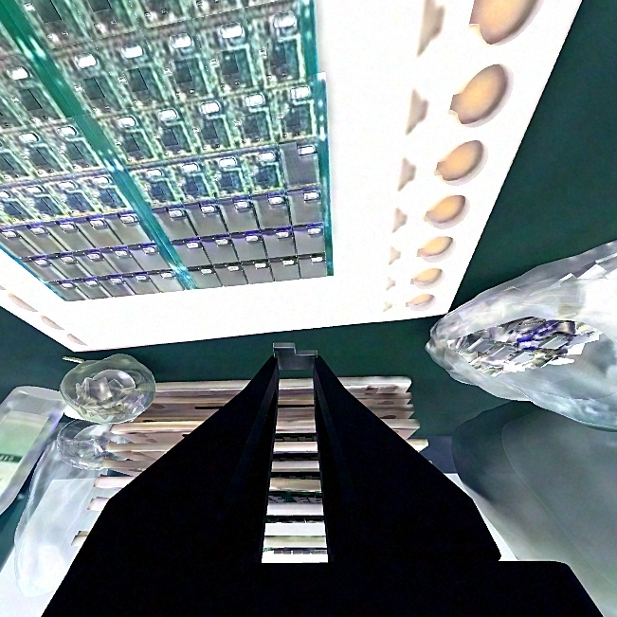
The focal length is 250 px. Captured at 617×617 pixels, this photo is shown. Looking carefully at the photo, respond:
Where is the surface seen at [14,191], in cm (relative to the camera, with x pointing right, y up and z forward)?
(-16.0, 6.4, 12.6)

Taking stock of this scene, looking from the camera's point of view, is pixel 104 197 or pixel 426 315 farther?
pixel 426 315

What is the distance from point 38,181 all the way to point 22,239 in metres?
0.048

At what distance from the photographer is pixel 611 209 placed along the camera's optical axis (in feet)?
0.548

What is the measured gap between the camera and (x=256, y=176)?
12.4cm

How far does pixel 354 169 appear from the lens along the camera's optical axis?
12.8 cm

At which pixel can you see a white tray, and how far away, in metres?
(465, 166), 0.137 metres

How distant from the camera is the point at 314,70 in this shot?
0.096 metres

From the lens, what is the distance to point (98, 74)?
0.093 metres

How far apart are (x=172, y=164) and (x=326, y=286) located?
0.404 feet

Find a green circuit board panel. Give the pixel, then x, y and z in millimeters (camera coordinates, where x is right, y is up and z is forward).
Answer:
[26,185], at (-151, 66, 124)

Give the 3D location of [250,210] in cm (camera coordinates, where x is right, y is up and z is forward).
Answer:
(-3.3, 5.6, 13.7)

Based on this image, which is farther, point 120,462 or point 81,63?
point 120,462

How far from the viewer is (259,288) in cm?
19.2

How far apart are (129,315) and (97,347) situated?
3.15 inches

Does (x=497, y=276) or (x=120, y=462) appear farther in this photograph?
(x=120, y=462)

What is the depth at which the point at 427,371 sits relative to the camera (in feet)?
1.108

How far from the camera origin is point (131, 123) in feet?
0.343

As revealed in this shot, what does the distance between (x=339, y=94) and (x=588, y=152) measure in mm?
145
